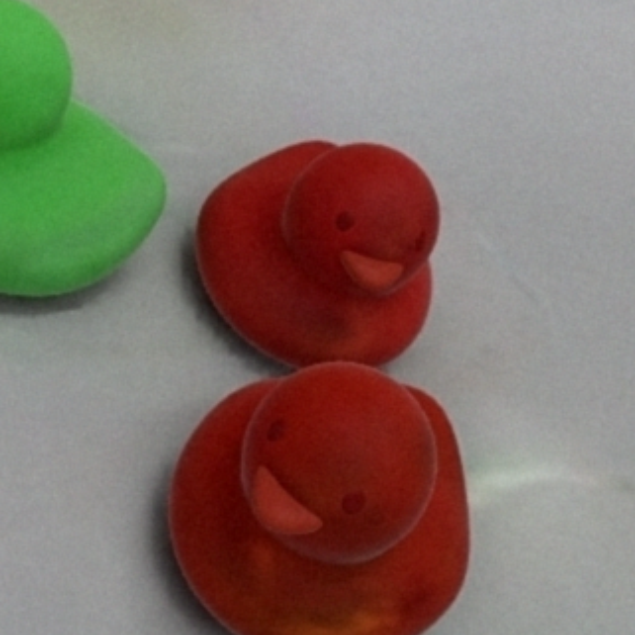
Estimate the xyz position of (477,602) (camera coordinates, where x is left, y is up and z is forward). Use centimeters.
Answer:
(-2.7, -4.7, 20.9)

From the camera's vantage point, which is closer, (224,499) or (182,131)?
(224,499)

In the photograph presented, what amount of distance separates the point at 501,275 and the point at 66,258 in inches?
4.38

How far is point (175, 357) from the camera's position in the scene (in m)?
0.221

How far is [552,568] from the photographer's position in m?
0.222

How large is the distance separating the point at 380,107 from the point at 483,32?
0.075 metres

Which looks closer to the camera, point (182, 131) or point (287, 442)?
point (287, 442)

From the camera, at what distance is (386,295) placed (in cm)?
22.4

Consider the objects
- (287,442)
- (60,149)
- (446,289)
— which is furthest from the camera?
(446,289)

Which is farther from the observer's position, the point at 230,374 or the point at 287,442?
the point at 230,374

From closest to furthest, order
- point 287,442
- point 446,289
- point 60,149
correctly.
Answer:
1. point 287,442
2. point 60,149
3. point 446,289

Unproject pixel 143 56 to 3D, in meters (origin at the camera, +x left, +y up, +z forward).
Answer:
(0.041, 0.061, 0.286)

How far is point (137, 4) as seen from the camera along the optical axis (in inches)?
11.86

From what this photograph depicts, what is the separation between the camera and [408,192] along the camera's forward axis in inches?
8.30

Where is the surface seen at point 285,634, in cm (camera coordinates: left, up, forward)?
(0.4, -4.4, 17.6)

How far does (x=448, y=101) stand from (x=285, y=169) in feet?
0.343

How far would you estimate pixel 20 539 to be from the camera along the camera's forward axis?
0.184 meters

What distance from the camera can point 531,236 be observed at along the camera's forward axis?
29.7 cm

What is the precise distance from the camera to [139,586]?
186mm

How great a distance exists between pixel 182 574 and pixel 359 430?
0.043 meters

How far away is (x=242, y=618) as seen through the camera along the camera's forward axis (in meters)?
0.176

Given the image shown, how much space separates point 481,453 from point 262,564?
0.072m
